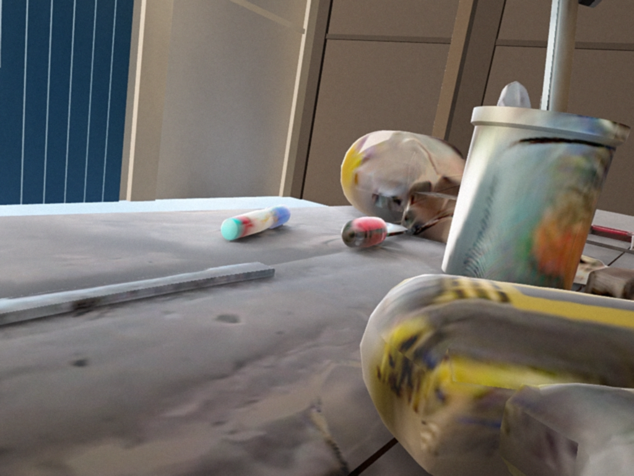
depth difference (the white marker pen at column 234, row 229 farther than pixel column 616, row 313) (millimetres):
247
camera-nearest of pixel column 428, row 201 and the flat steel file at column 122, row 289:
flat steel file at column 122, row 289
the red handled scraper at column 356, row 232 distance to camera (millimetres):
409
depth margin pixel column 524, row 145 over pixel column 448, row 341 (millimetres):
199
